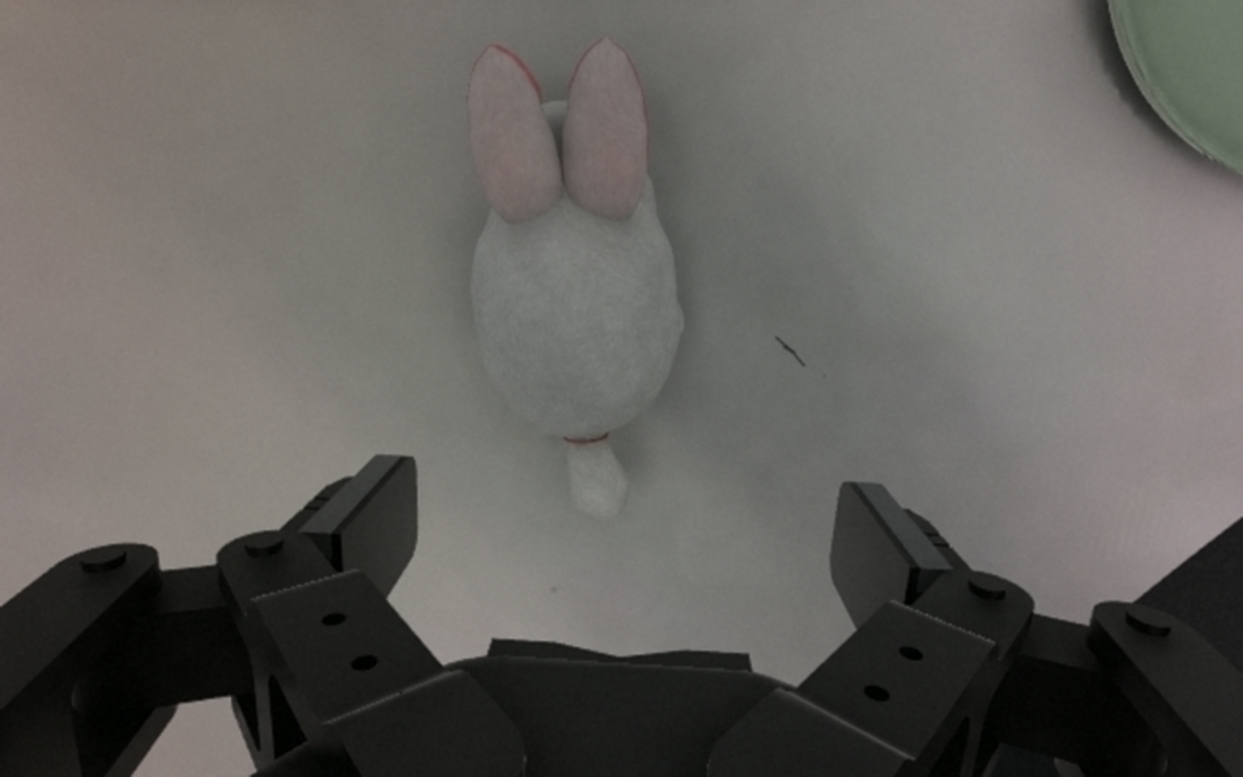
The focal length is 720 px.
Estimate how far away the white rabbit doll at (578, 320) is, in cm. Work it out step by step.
True size ≈ 15.5 cm
Endpoints: (554, 101), (601, 522)
Size in the image = √((601 − 554)² + (522 − 101)²) = 424 px
Distance from the camera = focal length × true size / size in the image = 720 × 15.5 / 424 = 26.3 cm
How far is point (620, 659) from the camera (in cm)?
8.4
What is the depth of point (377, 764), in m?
0.06
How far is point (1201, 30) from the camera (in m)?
0.28
